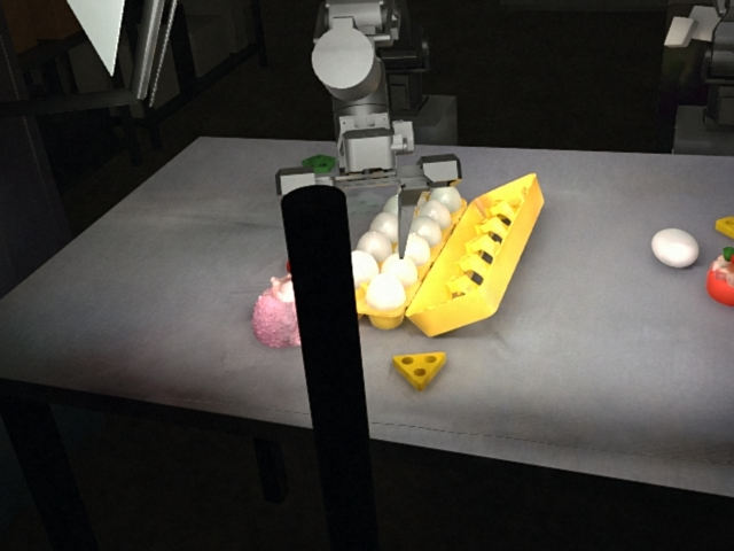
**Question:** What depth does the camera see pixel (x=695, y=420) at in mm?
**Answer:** Around 746 millimeters

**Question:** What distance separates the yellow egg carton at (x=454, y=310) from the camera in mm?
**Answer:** Around 841 millimeters

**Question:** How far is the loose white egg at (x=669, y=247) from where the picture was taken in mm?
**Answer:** Around 938 millimeters

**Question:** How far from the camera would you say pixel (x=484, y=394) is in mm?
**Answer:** Around 798 millimeters

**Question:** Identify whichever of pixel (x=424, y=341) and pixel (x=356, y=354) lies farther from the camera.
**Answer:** Pixel (x=424, y=341)

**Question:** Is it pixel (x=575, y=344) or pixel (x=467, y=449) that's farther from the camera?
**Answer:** Pixel (x=575, y=344)

